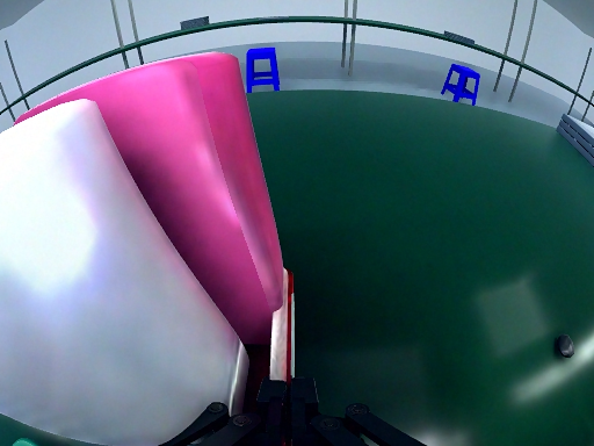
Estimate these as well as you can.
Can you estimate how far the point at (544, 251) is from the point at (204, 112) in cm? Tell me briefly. Close to 31.6 cm.
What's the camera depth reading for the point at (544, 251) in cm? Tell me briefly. Roughly 18.4 cm from the viewpoint.
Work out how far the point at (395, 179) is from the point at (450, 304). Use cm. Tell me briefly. Straight line: 14.1 cm.
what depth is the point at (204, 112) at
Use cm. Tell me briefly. Depth: 6.5 cm.
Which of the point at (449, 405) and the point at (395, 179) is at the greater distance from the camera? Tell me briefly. The point at (395, 179), I'd say.
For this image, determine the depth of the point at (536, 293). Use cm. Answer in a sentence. It's about 15.5 cm away.
